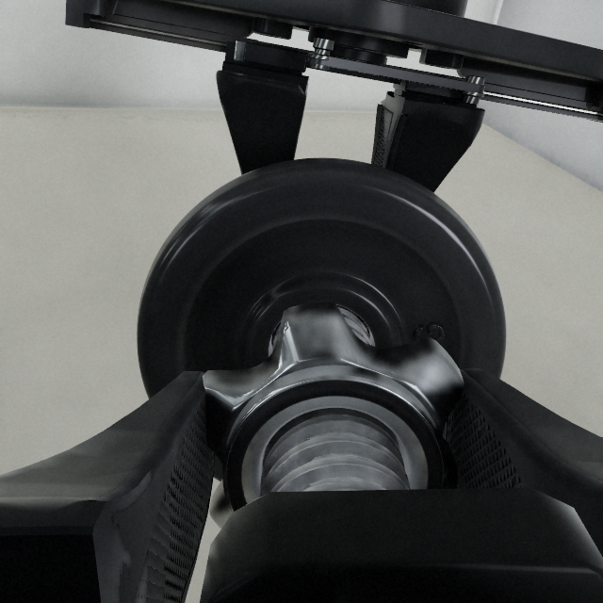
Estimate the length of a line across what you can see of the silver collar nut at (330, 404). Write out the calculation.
Real size ≈ 4.5 cm
Edge pixels: (205, 425), (463, 382)
Apparent size = √((463 − 205)² + (425 − 382)²) = 262 px
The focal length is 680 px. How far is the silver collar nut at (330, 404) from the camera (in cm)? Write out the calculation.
Depth = focal length × real size / apparent size = 680 × 4.5 / 262 = 11.7 cm
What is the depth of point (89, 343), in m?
0.37
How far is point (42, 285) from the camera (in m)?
0.41
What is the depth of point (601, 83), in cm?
19.7
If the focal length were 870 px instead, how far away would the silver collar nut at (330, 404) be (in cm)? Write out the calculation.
Depth = focal length × real size / apparent size = 870 × 4.5 / 262 = 14.9 cm
